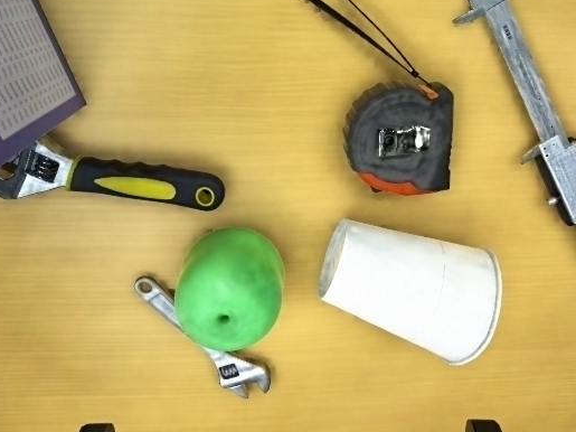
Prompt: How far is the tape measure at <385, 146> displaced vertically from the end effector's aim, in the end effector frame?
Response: 0.005 meters up.

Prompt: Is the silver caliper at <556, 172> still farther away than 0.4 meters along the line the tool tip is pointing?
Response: No.

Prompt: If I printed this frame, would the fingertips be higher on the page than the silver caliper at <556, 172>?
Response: No.

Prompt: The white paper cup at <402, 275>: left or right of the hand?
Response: Right.

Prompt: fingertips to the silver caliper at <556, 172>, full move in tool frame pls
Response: 0.183 meters to the right, then 0.024 meters down, then 0.231 meters forward.

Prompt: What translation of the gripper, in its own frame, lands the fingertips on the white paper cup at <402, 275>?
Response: 0.066 meters to the right, then 0.075 meters down, then 0.177 meters forward.

